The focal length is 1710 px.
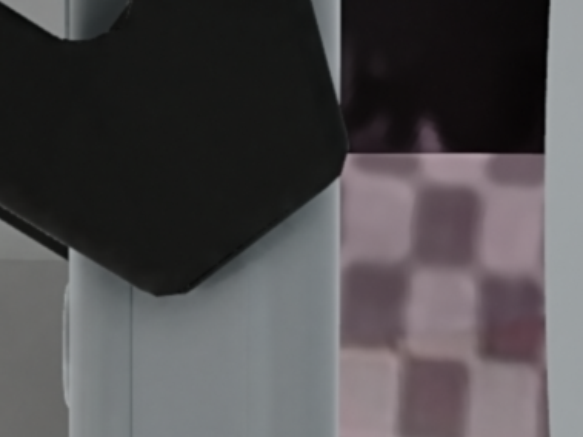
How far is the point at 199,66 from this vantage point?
9.9 centimetres

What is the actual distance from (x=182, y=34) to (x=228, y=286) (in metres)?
0.016

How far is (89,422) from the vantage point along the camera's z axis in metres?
0.103

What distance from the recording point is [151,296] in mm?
103

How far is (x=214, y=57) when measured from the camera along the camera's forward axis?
0.099 meters

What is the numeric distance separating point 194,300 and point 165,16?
0.057 ft

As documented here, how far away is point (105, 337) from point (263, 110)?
0.017 m

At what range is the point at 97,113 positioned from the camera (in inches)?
3.87

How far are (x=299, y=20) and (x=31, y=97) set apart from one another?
0.016m

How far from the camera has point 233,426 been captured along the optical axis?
10.3cm

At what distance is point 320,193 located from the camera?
106 mm

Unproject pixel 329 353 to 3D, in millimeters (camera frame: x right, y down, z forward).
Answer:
(2, 8, 106)

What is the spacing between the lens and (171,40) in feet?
0.323

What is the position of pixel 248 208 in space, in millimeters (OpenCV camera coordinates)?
(-3, -1, 100)

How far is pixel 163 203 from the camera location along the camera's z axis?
0.099 metres

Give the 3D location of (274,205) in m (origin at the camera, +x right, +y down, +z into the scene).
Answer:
(-0.001, -0.001, 0.100)
